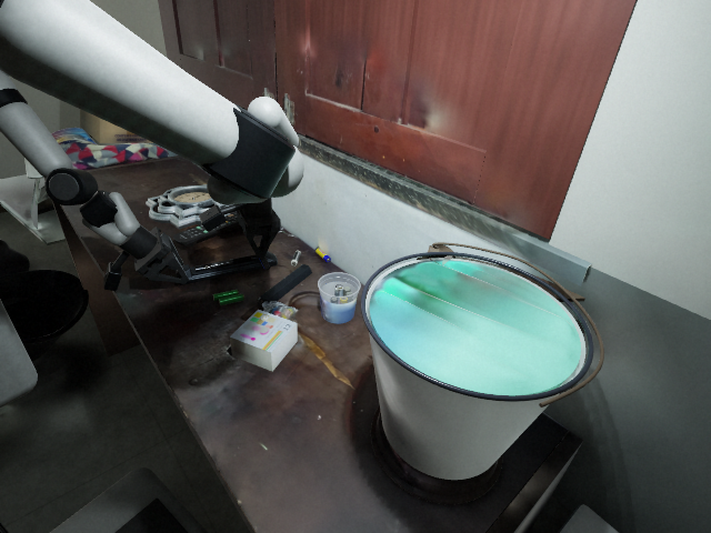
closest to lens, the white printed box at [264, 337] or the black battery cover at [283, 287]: the white printed box
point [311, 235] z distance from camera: 1.022 m
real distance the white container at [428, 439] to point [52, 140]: 0.770 m
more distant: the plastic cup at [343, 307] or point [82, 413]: point [82, 413]
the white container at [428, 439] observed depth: 0.456 m
